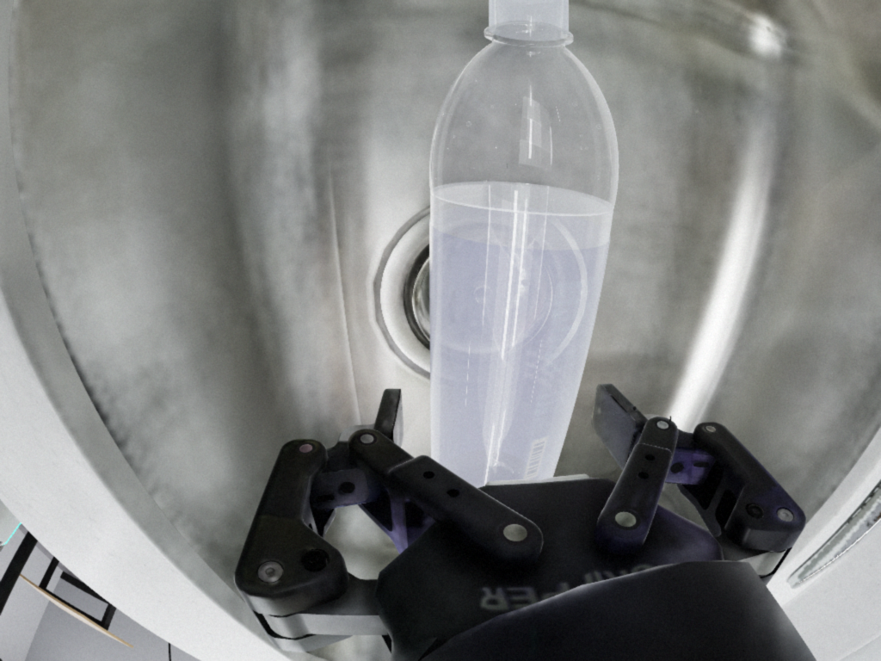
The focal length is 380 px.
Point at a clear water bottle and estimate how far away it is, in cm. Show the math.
Pixel: (520, 394)
Opposite edges: (429, 254), (607, 254)
Size in the image = 607 − 429 = 178 px
Physical size ≈ 6.5 cm
Distance from the camera = focal length × physical size / size in the image = 380 × 6.5 / 178 = 13.9 cm
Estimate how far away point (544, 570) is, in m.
0.066
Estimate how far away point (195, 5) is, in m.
0.080
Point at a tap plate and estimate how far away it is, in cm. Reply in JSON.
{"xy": [798, 574], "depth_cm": 12.5}
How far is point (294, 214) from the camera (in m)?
0.171
